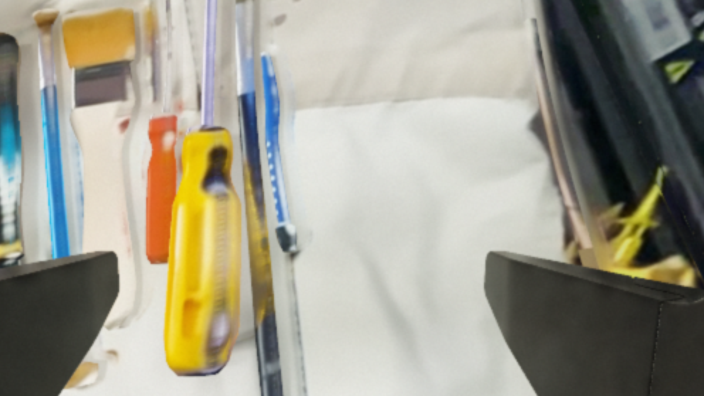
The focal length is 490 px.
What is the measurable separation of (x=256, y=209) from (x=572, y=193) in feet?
0.441

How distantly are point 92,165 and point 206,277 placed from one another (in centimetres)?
7.7

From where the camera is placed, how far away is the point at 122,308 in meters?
0.192

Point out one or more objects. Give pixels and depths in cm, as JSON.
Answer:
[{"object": "beige flat brush", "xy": [107, 105], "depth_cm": 21.0}, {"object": "red screwdriver", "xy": [163, 183], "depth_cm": 19.9}, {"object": "long brush", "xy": [261, 288], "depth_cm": 19.5}, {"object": "large yellow screwdriver", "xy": [210, 256], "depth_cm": 18.2}]

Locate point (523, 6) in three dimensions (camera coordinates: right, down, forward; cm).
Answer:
(8.2, -9.2, 23.8)

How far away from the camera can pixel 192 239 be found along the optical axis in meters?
0.182

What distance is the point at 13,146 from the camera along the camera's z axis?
0.200m

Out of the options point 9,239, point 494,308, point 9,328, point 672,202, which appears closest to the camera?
point 9,328

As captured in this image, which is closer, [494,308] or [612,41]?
[494,308]

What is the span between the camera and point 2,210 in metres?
0.192

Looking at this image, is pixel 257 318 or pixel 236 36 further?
pixel 236 36

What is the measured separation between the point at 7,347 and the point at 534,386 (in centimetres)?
9.2

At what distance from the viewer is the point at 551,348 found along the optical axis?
0.296 feet

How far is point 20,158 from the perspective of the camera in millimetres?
202

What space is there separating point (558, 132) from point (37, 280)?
206mm

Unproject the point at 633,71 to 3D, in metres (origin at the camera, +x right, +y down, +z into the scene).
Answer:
(0.126, -0.057, 0.227)

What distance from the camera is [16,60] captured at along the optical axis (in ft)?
0.694

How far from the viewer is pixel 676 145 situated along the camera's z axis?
0.220 m
